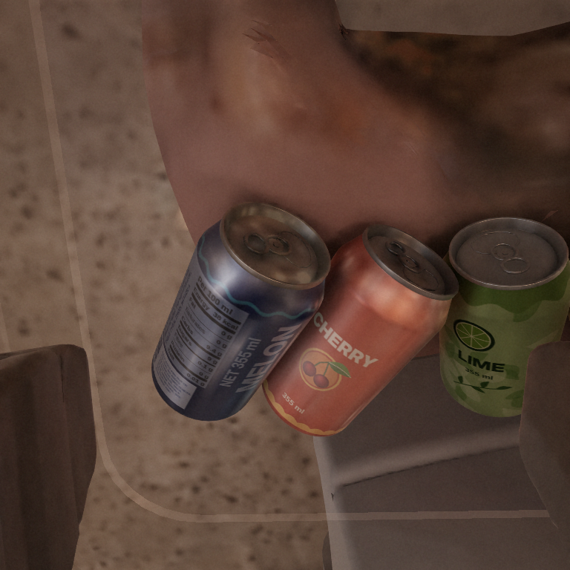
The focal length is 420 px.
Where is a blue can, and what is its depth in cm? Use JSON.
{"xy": [264, 261], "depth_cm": 18.0}
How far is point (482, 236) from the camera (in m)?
0.23
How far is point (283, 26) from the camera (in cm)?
17.3
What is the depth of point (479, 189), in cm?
24.0
